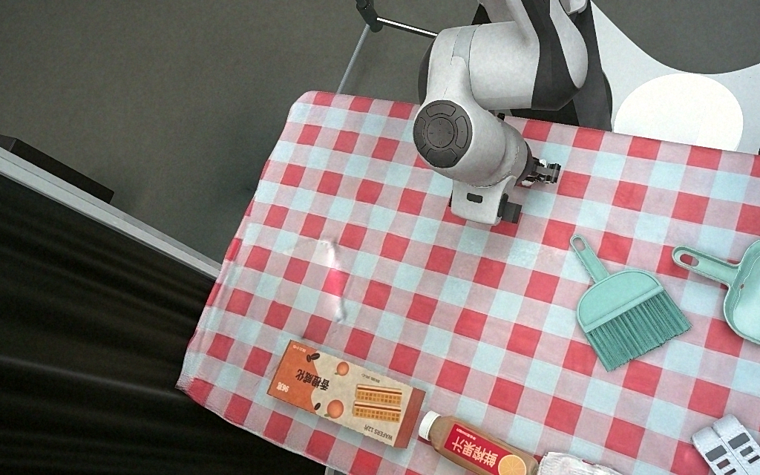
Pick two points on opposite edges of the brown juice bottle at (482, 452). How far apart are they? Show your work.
Actual size ≈ 5.3 cm
Opposite edges: (472, 472), (491, 435)
Size in pixels = √((491 − 472)² + (472 − 435)²) = 42 px
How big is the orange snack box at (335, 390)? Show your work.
Actual size ≈ 22.6 cm
Opposite edges: (277, 368), (416, 421)
Size in pixels = √((416 − 277)² + (421 − 368)²) = 149 px
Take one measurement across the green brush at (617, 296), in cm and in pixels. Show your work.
Actual size ≈ 18.6 cm
Opposite edges: (579, 234), (650, 350)
Size in pixels = √((650 − 579)² + (350 − 234)²) = 136 px
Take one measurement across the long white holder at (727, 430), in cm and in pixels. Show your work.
Actual size ≈ 6.0 cm
Opposite edges: (710, 467), (751, 435)
Size in pixels = √((751 − 710)² + (467 − 435)²) = 52 px
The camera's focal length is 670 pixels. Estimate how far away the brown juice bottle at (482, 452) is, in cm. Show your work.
Distance from the camera = focal length × actual size / size in pixels = 670 × 5.3 / 42 = 84.5 cm
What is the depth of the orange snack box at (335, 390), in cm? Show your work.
Distance from the camera = focal length × actual size / size in pixels = 670 × 22.6 / 149 = 101.6 cm
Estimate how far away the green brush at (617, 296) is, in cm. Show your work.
Distance from the camera = focal length × actual size / size in pixels = 670 × 18.6 / 136 = 91.6 cm
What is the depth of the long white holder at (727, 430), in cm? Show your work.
Distance from the camera = focal length × actual size / size in pixels = 670 × 6.0 / 52 = 77.3 cm
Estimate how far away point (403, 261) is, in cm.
106.2
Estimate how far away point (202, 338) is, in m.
1.16
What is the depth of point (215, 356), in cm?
113.0
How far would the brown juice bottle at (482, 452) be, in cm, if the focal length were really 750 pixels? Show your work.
Distance from the camera = focal length × actual size / size in pixels = 750 × 5.3 / 42 = 94.6 cm
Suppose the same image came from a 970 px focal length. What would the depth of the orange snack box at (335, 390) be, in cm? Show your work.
Distance from the camera = focal length × actual size / size in pixels = 970 × 22.6 / 149 = 147.1 cm
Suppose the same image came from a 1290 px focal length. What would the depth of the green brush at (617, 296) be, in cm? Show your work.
Distance from the camera = focal length × actual size / size in pixels = 1290 × 18.6 / 136 = 176.4 cm
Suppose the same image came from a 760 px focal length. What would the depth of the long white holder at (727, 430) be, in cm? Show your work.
Distance from the camera = focal length × actual size / size in pixels = 760 × 6.0 / 52 = 87.7 cm
